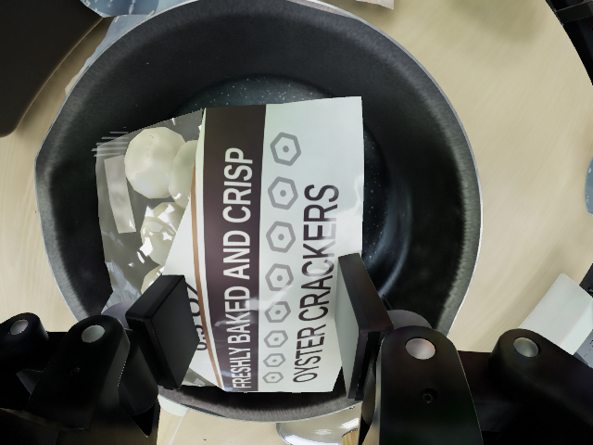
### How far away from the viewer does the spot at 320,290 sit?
The camera sees the spot at 320,290 at a depth of 0.071 metres.

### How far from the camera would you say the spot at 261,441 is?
The spot at 261,441 appears at a camera distance of 0.245 metres.

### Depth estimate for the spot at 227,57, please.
Seen from the camera, the spot at 227,57 lies at a depth of 0.095 metres.

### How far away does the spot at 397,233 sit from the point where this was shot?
The depth of the spot at 397,233 is 0.139 metres.

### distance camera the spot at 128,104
The range from the camera to the spot at 128,104 is 0.087 metres.

